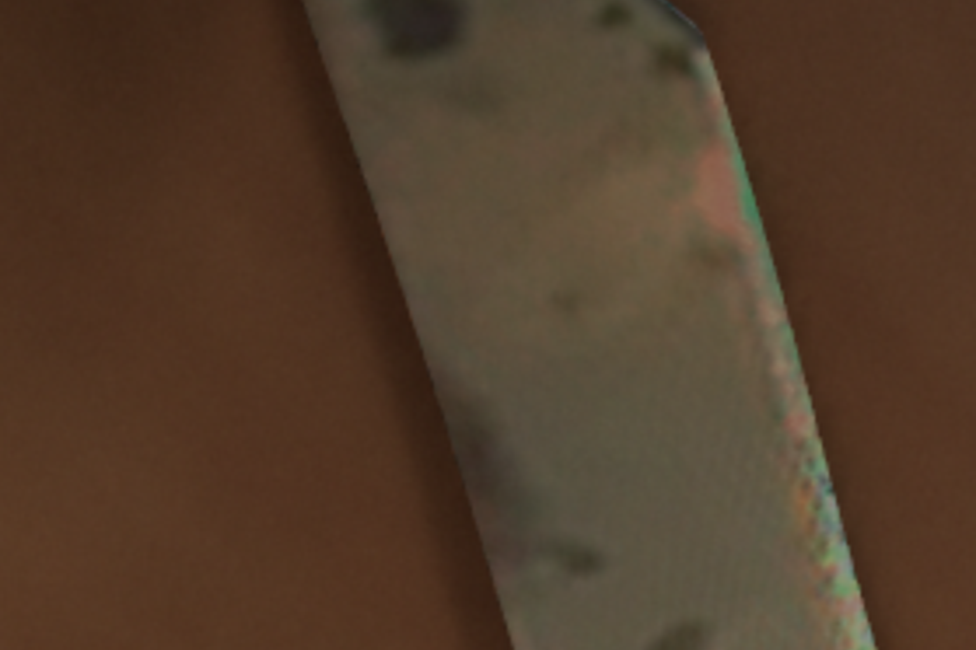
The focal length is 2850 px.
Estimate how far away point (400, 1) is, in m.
0.12
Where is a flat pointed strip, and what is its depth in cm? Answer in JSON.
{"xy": [690, 543], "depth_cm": 14.3}
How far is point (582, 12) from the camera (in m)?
0.13
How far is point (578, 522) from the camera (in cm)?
14.1
